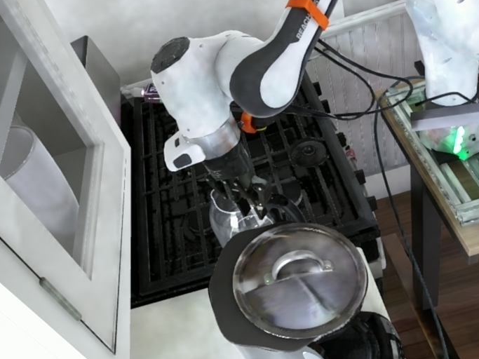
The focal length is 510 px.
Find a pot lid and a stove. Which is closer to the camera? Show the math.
Pot lid: at (281, 297), depth ≈ 71.0 cm
Stove: at (150, 286), depth ≈ 113.6 cm
Compare the depths: 71.0 < 113.6
Closer: pot lid
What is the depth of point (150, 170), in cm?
145.4
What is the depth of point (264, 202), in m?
0.894
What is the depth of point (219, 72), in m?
0.757
